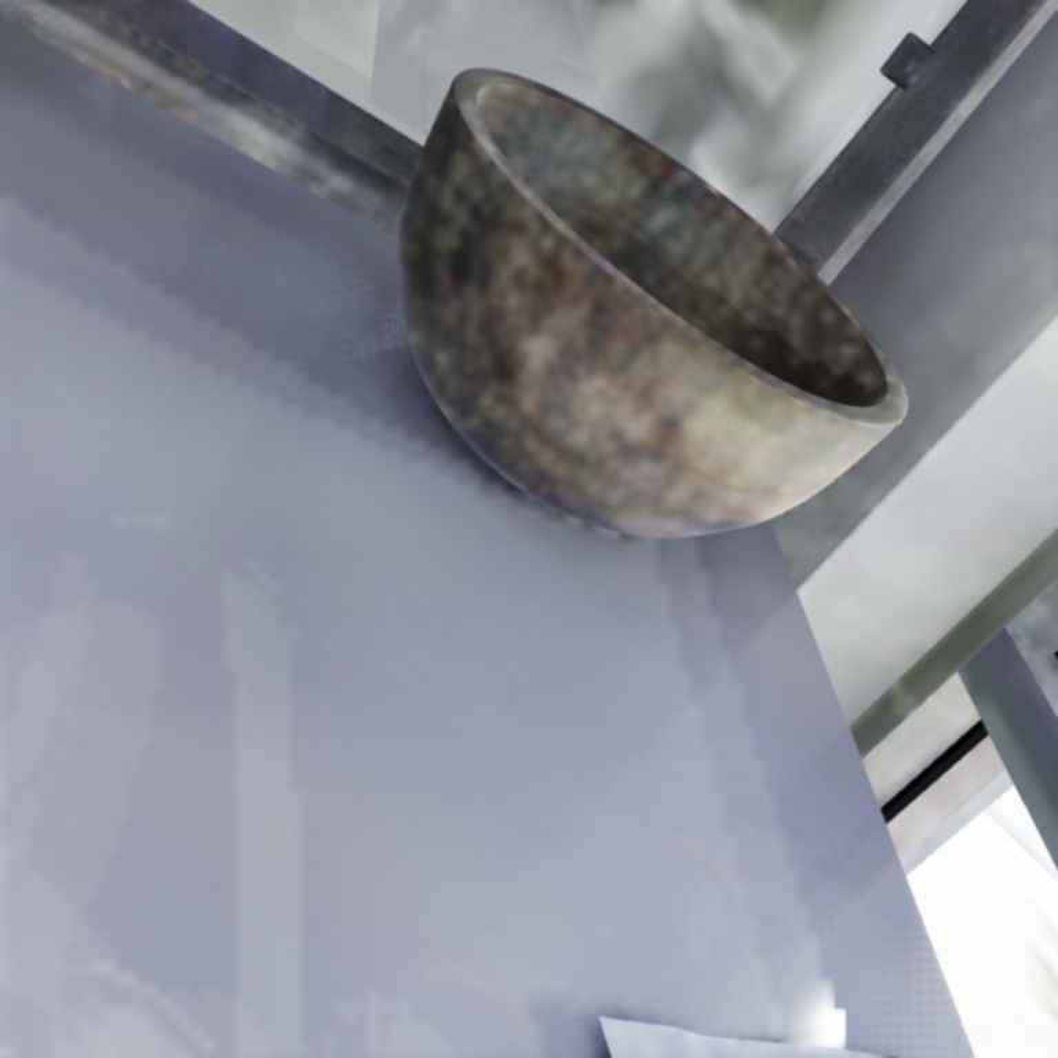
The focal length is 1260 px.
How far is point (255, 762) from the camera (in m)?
0.443
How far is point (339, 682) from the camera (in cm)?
50.0
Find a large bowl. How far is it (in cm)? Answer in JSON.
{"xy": [553, 227], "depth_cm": 57.8}
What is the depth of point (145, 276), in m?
0.646
